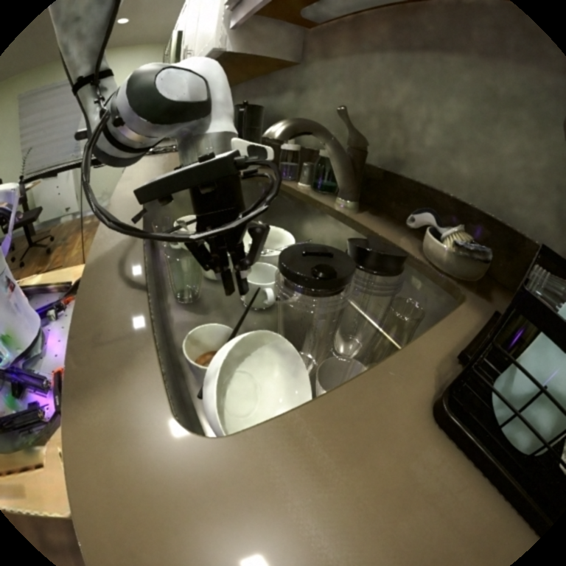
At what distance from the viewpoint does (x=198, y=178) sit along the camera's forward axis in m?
0.225

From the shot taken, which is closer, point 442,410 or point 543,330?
point 543,330

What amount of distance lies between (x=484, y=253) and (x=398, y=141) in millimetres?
367

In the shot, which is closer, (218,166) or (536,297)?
(536,297)

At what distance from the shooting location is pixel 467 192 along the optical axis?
38.0 cm

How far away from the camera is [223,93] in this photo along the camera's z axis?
0.847 ft

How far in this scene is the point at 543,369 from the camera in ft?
0.310

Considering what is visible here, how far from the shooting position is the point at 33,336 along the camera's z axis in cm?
29.9

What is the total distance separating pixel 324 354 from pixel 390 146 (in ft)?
1.665

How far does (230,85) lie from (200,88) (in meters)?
1.385

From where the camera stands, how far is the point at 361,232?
1.567 ft

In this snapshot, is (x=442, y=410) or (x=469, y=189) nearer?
(x=442, y=410)

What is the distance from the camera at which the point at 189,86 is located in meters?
0.202

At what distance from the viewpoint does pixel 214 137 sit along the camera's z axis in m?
0.266

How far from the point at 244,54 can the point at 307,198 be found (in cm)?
57.6

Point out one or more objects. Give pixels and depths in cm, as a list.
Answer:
- black dish rack [473,428]: 13.3 cm
- faucet handle [355,135]: 45.5 cm

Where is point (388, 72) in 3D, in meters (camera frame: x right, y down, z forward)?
(0.259, -0.520, 0.424)

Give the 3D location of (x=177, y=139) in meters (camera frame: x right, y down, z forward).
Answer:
(-0.140, -0.190, 0.273)
